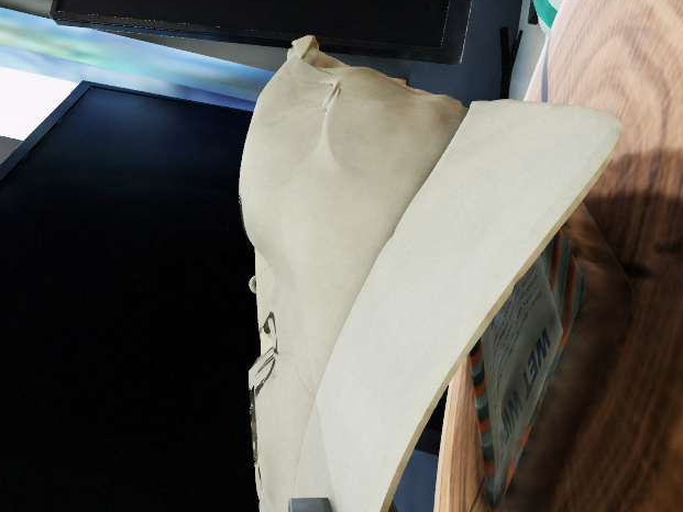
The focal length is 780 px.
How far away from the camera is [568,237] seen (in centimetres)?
21.9

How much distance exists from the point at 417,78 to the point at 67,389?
561 mm

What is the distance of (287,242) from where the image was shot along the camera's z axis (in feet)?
0.62

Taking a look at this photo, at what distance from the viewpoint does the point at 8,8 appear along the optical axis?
70.1 cm

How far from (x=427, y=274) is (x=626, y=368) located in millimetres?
71

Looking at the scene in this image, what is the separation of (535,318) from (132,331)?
32.3cm

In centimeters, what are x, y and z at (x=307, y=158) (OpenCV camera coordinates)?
(-0.9, -2.4, 19.6)

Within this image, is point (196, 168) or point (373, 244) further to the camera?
point (196, 168)

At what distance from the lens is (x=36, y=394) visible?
1.414ft

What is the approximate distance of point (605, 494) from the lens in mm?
182

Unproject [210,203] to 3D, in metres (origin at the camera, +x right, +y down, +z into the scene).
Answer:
(-0.105, -0.042, 0.618)

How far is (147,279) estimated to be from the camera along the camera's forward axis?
53.0 centimetres

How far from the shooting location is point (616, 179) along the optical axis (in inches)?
8.97

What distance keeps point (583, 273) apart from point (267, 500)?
0.10 metres

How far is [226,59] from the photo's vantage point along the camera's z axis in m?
0.71

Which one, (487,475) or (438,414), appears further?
(438,414)

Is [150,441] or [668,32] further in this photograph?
[150,441]
